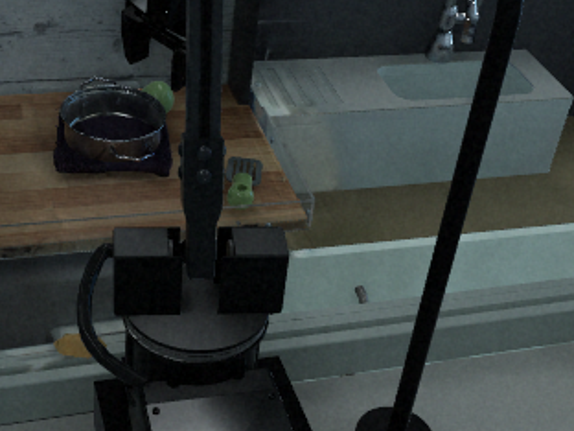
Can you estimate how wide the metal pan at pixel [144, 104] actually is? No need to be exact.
That'd be about 10 centimeters.
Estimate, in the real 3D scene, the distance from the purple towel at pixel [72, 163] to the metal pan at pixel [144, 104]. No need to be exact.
roughly 11 centimeters
